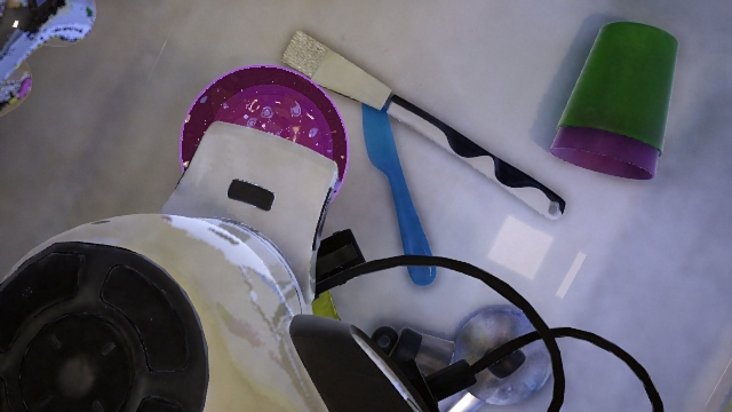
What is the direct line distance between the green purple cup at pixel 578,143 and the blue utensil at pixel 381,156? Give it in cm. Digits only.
15.0

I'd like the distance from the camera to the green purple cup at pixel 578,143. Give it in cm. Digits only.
54.3

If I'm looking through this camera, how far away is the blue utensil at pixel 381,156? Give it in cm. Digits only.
60.3

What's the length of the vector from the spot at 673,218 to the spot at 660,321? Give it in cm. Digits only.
8.5

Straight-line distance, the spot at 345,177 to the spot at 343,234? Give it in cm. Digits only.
16.4

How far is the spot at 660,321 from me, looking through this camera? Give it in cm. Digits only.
53.2

